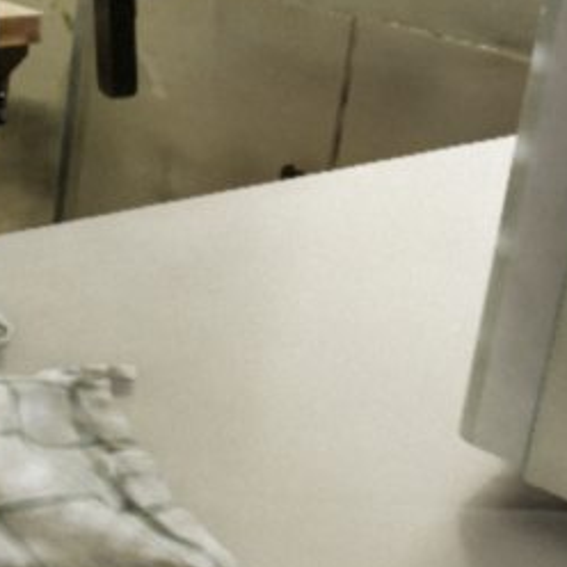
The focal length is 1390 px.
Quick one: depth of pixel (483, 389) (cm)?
Approximately 40 cm.
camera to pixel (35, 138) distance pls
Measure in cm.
The camera is 212 cm from pixel (35, 138).
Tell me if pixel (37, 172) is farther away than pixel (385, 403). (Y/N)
Y.
